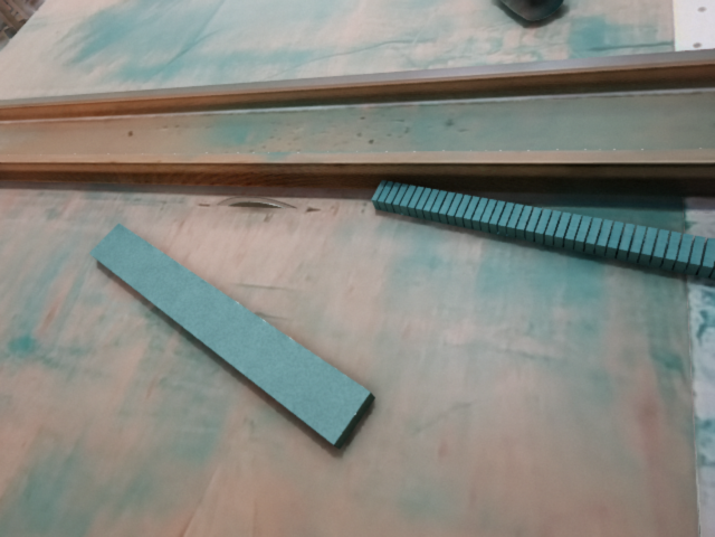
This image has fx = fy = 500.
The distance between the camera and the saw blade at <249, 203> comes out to 57 cm.
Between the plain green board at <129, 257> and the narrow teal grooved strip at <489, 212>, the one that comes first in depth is the narrow teal grooved strip.
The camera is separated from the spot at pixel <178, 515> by 41 cm.
